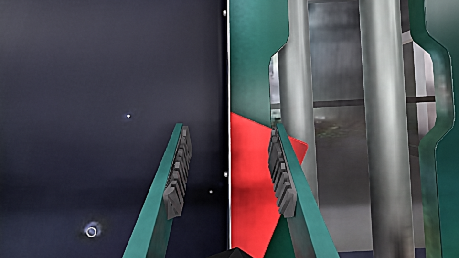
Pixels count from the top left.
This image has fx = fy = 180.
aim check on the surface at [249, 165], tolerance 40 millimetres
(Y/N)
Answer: N
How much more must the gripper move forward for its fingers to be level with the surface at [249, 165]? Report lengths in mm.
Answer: 22 millimetres
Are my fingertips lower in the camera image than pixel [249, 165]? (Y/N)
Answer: N
